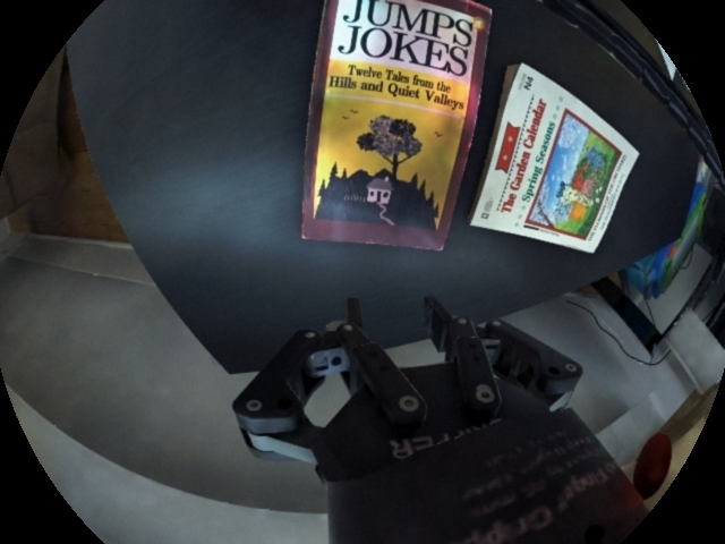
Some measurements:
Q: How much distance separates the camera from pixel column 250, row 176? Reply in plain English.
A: Somewhere near 6.4 inches.
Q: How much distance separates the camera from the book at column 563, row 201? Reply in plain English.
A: Somewhere near 7.0 inches.
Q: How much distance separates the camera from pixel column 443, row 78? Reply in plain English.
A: Somewhere near 4.8 inches.
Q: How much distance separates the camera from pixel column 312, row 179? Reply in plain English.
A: Somewhere near 6.2 inches.
